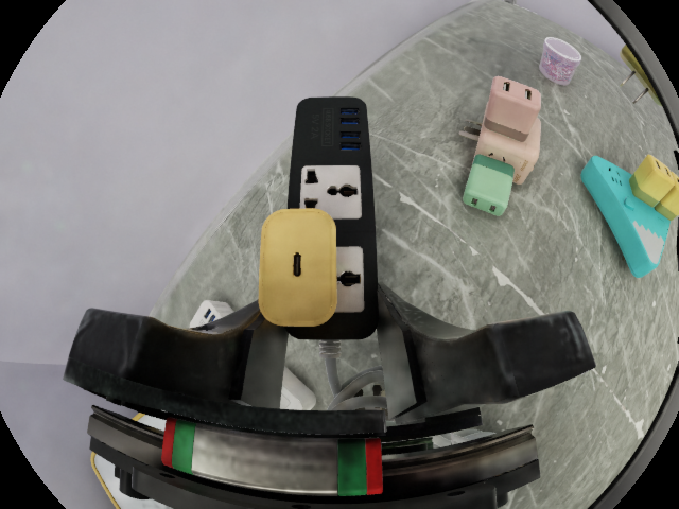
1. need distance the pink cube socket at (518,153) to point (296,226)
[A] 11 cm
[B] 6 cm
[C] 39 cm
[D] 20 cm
[D]
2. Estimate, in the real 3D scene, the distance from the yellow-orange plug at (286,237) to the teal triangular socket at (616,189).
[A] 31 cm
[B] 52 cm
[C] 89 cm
[A]
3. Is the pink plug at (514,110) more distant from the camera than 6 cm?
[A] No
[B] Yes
[B]
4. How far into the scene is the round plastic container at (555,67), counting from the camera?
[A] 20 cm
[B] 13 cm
[A]
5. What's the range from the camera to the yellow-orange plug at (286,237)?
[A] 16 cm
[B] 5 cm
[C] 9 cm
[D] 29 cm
[C]
